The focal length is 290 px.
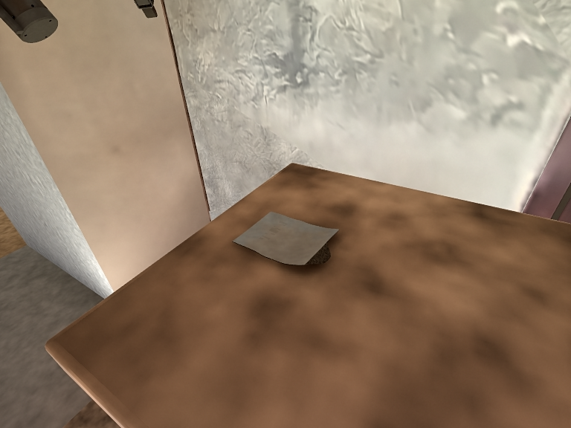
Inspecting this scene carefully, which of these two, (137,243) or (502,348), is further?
(137,243)

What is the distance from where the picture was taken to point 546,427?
12.3 centimetres

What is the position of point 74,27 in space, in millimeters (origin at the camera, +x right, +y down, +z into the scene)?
(-938, -829, 1296)

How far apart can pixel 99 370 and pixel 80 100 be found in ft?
5.39

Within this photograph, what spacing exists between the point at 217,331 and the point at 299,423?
0.211ft

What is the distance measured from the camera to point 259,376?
14.5 centimetres

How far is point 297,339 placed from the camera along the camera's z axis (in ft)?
0.53

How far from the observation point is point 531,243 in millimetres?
219

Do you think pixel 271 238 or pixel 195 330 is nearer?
pixel 195 330

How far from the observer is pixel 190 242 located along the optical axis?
234 millimetres

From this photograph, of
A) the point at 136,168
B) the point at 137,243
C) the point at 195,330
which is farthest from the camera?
the point at 137,243

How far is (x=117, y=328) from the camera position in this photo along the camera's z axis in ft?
0.56

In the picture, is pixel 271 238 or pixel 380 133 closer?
pixel 271 238

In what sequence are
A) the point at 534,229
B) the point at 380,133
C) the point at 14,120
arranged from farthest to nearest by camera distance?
the point at 14,120
the point at 380,133
the point at 534,229

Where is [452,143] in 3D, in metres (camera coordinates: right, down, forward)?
(0.239, -0.101, 0.417)

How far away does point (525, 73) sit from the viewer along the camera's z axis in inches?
13.43

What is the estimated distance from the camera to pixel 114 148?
1.58m

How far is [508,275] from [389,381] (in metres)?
0.12

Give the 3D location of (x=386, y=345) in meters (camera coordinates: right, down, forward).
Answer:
(0.054, 0.071, 0.156)

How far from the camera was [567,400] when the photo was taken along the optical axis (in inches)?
5.17

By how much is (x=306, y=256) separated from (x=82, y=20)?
1.71 m

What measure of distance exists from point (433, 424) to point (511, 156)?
39.2 centimetres

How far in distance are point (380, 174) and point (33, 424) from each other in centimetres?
199.0
